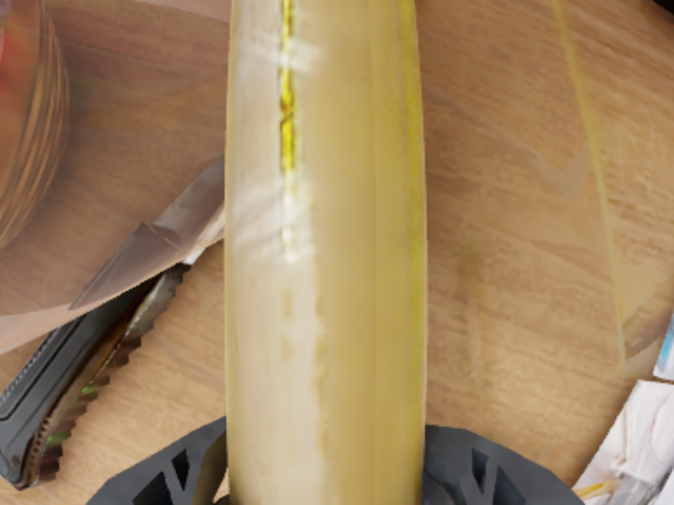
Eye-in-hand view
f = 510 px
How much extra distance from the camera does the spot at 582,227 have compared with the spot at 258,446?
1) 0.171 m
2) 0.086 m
2) 0.086 m
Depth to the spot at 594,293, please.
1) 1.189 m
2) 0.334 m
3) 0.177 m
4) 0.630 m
3) 0.177 m
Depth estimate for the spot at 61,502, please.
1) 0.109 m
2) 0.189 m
2) 0.189 m
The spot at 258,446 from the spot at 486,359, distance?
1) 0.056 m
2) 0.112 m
2) 0.112 m
